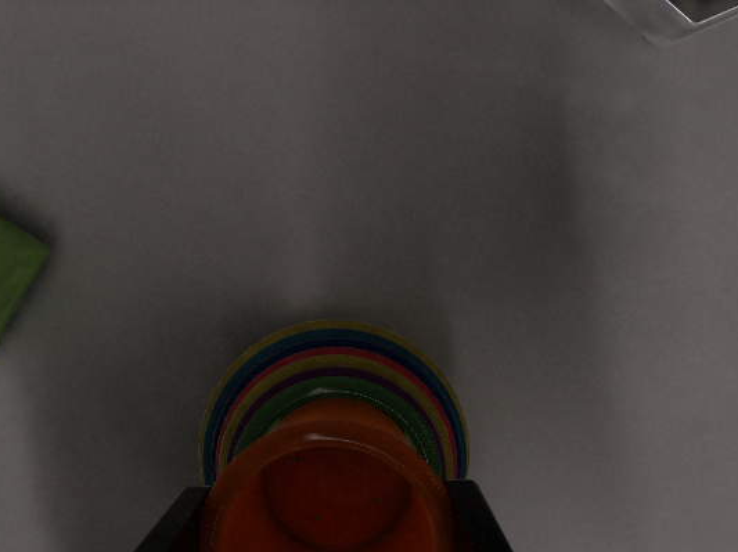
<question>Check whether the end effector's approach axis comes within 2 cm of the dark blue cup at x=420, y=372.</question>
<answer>no</answer>
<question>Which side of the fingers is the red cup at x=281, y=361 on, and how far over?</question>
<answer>left 1.6 cm</answer>
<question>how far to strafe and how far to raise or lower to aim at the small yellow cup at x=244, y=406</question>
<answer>left 2.6 cm and up 1.7 cm</answer>
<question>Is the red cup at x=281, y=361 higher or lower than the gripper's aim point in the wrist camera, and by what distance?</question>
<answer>up 2.8 cm</answer>
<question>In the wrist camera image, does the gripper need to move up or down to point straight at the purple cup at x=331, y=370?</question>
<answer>up</answer>
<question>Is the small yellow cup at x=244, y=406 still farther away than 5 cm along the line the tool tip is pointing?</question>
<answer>no</answer>
